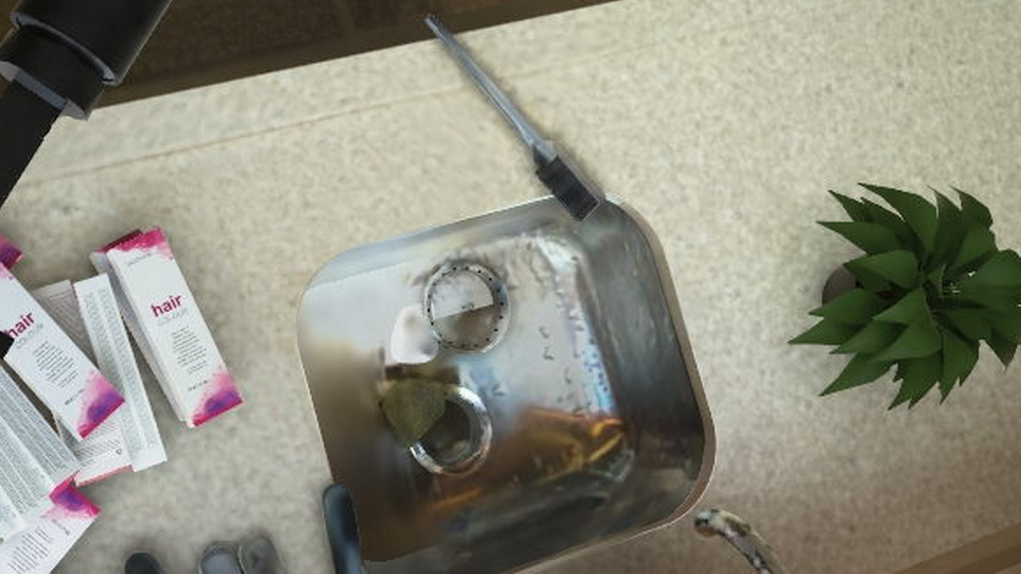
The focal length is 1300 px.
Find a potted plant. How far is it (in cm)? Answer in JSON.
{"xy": [937, 335], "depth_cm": 117.4}
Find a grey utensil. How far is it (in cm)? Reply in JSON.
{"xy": [569, 194], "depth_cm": 126.0}
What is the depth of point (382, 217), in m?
1.211
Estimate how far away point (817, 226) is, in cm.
134.5
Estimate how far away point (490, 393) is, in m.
1.395
